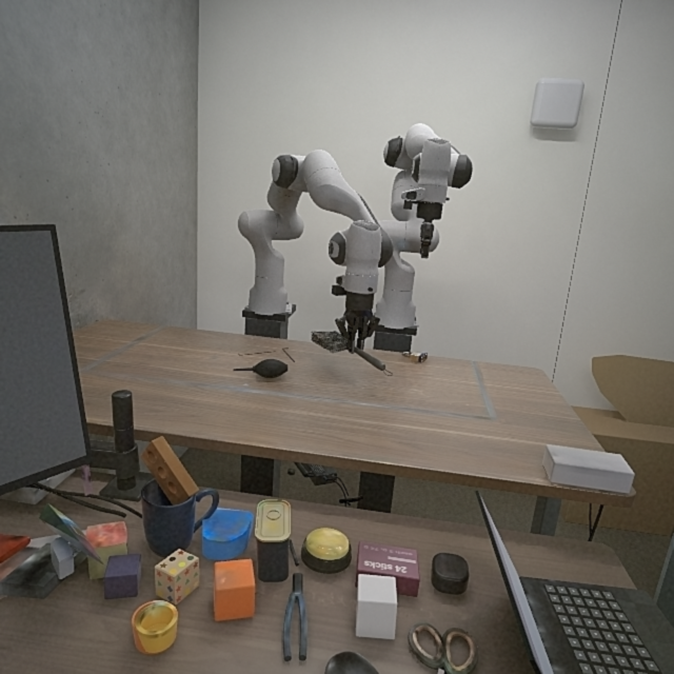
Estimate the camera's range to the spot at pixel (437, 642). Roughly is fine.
Maybe 0.68 m.
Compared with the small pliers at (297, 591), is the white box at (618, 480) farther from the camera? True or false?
true
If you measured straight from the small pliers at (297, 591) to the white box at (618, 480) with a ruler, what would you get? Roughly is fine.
Best guess: 0.60 m.
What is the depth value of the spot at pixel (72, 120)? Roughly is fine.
Roughly 1.50 m.
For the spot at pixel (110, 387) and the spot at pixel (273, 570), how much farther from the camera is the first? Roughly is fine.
About 0.44 m.
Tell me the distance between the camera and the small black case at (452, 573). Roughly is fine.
The small black case at (452, 573) sits about 0.78 m away.
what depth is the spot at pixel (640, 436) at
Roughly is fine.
Estimated at 2.18 m.
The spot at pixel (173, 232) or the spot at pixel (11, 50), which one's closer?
The spot at pixel (11, 50) is nearer.
